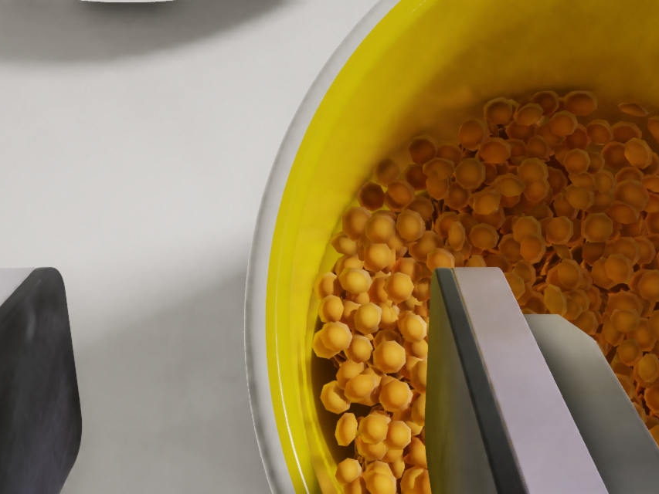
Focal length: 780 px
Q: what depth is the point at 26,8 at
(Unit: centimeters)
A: Around 17.4 centimeters.
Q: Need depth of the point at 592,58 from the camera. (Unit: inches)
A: Around 4.0 inches.
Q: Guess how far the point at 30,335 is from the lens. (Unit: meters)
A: Around 0.069 meters.
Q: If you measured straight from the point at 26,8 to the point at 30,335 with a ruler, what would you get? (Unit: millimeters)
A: Around 128 millimeters.
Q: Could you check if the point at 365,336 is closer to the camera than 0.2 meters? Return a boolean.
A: True
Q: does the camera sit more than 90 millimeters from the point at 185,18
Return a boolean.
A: True
